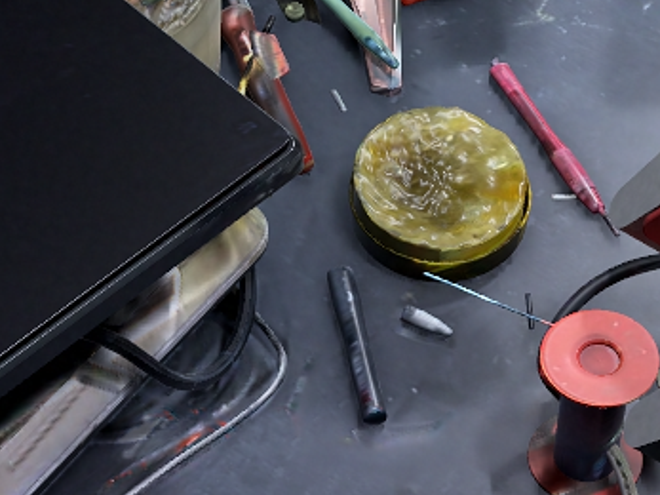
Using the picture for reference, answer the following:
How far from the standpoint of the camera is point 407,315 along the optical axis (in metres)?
1.370

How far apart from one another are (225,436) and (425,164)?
14.8cm

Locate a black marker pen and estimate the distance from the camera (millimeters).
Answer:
[343, 282], 1375 millimeters

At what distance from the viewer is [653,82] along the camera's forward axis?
4.784ft

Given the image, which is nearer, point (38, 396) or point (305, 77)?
point (38, 396)

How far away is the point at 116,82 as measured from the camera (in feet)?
4.217

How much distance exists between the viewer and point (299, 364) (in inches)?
53.63

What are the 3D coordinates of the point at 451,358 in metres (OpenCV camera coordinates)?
(0.048, 0.044, 1.366)

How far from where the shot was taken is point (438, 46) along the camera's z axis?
146.7 cm

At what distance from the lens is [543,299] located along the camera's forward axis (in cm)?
138.5

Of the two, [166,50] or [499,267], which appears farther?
[499,267]

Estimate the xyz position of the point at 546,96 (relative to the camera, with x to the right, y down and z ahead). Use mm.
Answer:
(91, -63, 1452)

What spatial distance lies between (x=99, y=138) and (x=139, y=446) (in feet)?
0.442

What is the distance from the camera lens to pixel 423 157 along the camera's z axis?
1.408m

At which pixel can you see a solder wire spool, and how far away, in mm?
(611, 347), 1290 mm

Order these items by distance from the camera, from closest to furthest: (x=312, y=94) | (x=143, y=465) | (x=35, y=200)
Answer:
(x=35, y=200) → (x=143, y=465) → (x=312, y=94)

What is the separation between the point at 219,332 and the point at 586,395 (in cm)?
17.0

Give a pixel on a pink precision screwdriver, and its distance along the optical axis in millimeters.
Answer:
(520, 98), 1442 millimeters

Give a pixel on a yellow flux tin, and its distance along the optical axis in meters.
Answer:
[428, 162], 1.408 meters

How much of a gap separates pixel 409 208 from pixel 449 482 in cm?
12.3

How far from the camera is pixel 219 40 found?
143.8cm
